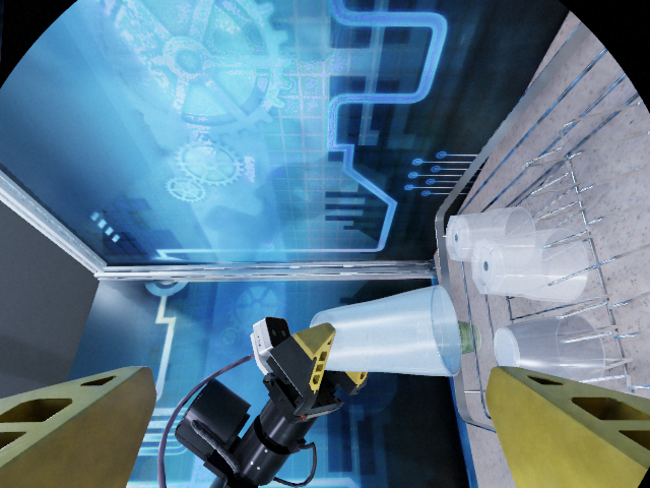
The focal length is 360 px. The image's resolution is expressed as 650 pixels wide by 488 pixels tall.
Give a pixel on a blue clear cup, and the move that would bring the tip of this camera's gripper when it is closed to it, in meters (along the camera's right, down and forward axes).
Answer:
(433, 345), offset (0.092, 0.045, 0.199)

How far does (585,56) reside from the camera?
1.349 ft

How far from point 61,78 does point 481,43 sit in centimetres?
59.6

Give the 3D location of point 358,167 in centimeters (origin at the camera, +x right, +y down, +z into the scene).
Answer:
(6.2, -14.6, 67.9)

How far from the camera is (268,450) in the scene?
38.7 cm

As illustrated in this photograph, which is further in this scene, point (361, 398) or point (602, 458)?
point (361, 398)

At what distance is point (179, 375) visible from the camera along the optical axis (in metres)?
0.880

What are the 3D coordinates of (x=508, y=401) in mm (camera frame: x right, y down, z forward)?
(46, 40, 90)

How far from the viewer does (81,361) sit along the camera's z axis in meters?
0.895

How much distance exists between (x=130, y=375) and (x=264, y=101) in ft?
1.742

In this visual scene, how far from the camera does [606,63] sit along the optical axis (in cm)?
38.1

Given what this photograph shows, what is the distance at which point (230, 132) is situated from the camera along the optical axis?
608 millimetres

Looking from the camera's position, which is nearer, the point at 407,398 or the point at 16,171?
the point at 16,171

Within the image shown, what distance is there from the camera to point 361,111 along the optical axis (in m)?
0.569

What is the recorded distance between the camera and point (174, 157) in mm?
657

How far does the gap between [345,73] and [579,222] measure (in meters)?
0.359

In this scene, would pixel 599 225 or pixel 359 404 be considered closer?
pixel 599 225

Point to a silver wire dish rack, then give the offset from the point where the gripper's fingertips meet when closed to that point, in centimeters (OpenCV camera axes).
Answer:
[600,126], offset (27.2, -15.5, 25.1)

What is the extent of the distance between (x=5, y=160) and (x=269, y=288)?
0.622 m
